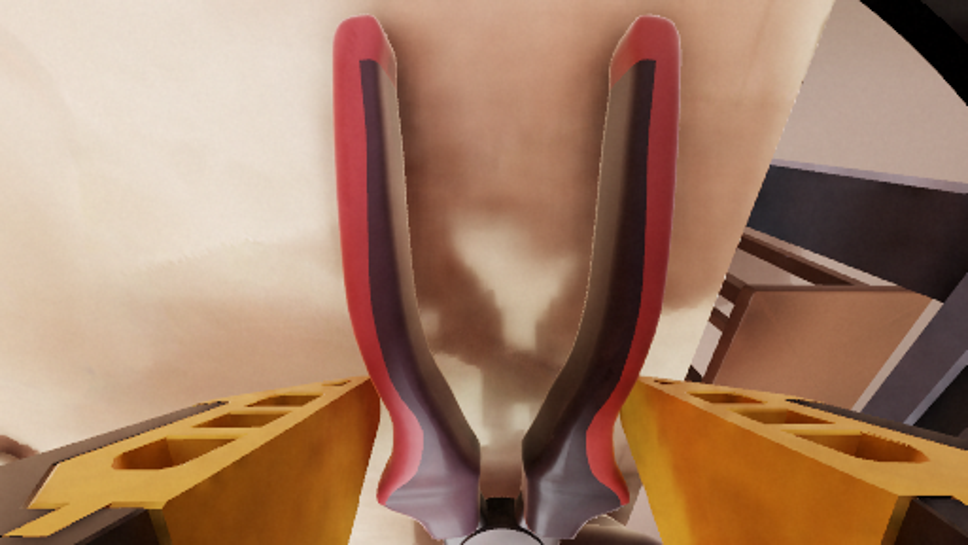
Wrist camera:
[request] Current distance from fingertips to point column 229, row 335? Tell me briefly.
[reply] The distance from the fingertips to point column 229, row 335 is 9.8 centimeters.
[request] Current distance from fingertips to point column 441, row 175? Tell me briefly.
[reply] The distance from the fingertips to point column 441, row 175 is 6.4 centimeters.
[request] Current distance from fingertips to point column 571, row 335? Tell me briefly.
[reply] The distance from the fingertips to point column 571, row 335 is 3.9 centimeters.
